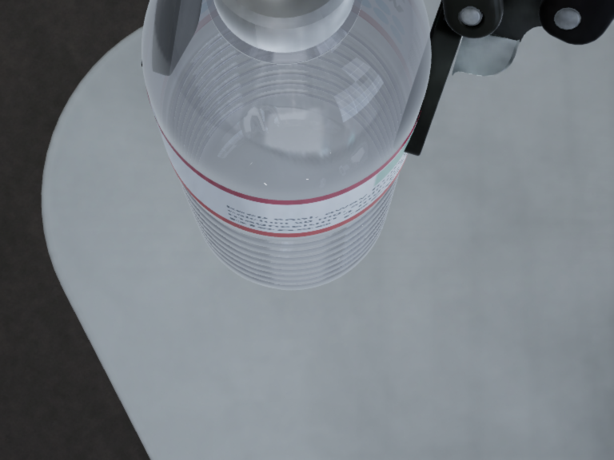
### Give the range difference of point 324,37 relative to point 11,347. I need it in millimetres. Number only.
-975

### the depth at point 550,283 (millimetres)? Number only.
480

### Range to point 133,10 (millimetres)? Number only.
1281

